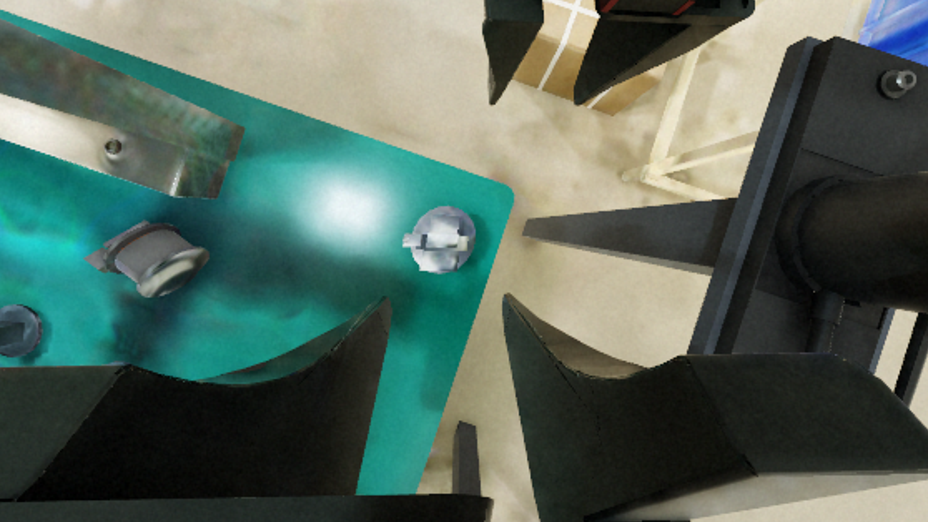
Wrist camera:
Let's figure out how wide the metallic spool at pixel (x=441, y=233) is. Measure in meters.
0.035
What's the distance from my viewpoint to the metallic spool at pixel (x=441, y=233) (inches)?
6.1
